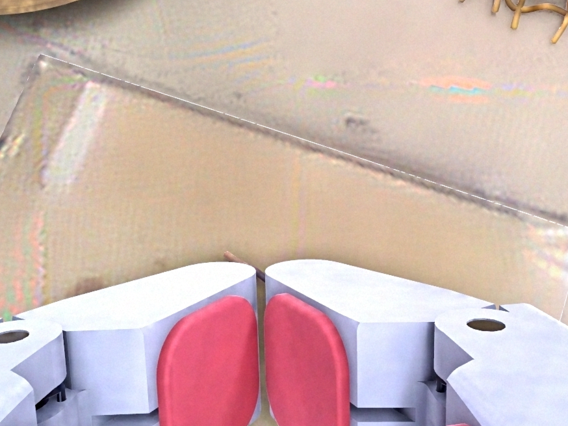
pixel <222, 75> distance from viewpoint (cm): 18.5
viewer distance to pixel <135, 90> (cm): 18.1
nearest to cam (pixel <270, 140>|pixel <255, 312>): pixel <255, 312>
